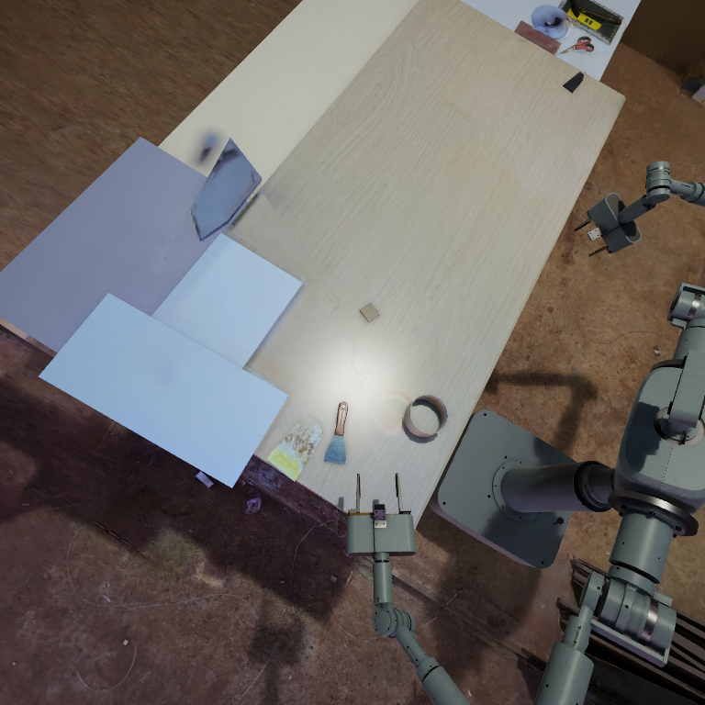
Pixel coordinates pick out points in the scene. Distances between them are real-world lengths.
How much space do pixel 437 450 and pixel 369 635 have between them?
128.6 cm

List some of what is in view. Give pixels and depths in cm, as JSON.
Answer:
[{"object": "scraper", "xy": [335, 453], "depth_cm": 129.7}, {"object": "pale wood panel", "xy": [488, 163], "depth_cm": 171.4}, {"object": "flat mottled slab", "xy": [295, 446], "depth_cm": 129.0}]

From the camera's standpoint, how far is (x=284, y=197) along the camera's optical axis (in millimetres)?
1534

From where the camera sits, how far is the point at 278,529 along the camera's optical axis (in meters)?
2.201

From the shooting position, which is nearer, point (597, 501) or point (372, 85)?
point (597, 501)

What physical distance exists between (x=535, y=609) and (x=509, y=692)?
15.57 inches

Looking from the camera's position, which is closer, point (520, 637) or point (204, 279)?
point (204, 279)

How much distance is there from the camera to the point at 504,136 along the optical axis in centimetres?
176.8

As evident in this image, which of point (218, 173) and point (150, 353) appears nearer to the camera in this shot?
point (150, 353)

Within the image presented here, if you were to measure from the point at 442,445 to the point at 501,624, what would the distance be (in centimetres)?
131.4

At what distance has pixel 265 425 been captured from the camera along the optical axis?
1.264 meters

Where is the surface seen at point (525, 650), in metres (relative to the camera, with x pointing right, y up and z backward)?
(0.791, -1.362, -2.107)

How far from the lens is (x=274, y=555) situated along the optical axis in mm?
2164

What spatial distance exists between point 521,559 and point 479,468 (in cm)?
39.1

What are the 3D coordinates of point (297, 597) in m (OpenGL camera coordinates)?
(-0.252, -1.128, -2.126)

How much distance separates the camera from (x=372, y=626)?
2.134 meters

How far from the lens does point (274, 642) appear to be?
205.7 centimetres

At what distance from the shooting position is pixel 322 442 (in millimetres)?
1307
